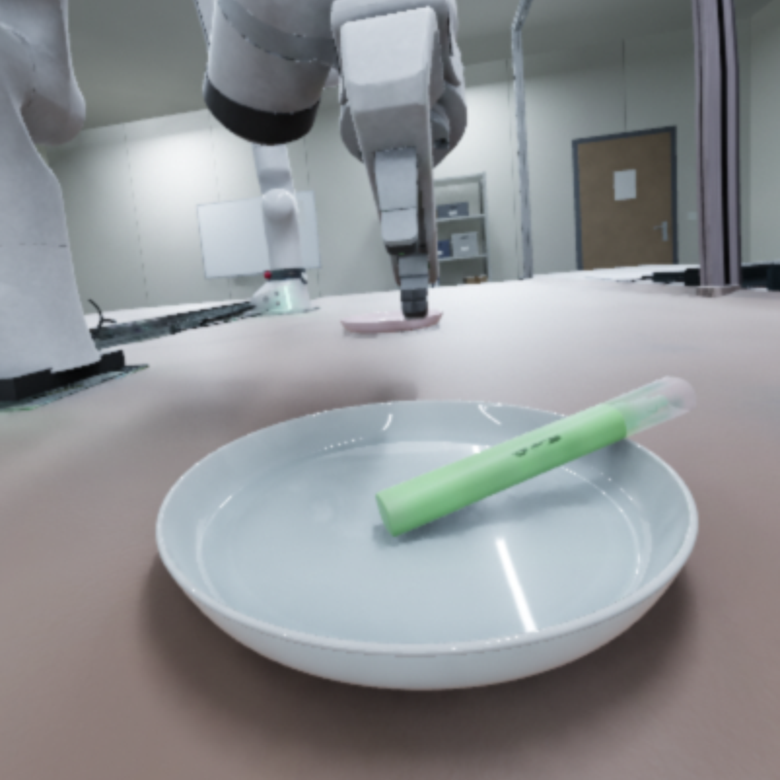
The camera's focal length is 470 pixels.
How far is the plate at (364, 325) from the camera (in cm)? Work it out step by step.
Actual span ~ 16.2 cm
Edges: (342, 323), (439, 319)
Apparent span = sqrt((439 - 342)**2 + (323 - 319)**2) = 97 px
Depth = focal length * actual span / apparent span = 470 * 16.2 / 97 = 78.5 cm
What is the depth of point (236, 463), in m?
0.225
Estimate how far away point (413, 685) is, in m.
0.102
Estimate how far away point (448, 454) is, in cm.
23.8
